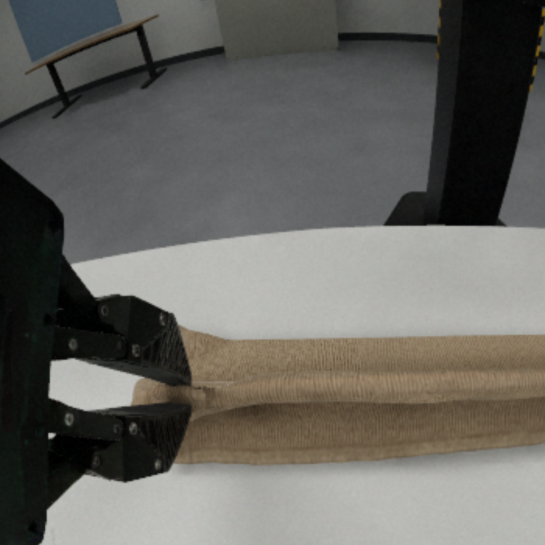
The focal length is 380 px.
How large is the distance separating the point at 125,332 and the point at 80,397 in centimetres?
18.8

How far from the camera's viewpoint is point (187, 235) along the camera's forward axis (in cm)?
166.2

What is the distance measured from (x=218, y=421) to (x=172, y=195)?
184.9 centimetres

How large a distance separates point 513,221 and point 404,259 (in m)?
1.463

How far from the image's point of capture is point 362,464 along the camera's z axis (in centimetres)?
19.6

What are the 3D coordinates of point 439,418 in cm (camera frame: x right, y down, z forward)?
(9.9, 8.5, 19.6)

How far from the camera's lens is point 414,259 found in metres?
0.301

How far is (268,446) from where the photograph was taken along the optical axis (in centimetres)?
20.8

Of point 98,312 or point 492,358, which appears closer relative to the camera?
point 98,312

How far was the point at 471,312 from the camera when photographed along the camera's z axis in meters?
0.255

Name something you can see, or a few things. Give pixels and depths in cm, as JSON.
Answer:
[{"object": "long brown towel", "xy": [326, 393], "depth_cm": 17.8}]

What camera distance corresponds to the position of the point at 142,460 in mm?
126

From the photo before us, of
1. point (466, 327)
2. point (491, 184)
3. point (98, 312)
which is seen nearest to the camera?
point (98, 312)

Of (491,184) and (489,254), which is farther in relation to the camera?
(491,184)

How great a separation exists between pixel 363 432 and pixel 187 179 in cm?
197.7

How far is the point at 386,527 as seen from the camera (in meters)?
0.167

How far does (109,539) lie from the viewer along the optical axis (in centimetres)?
18.6

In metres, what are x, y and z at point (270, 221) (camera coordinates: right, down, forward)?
(-0.012, -0.218, 1.622)
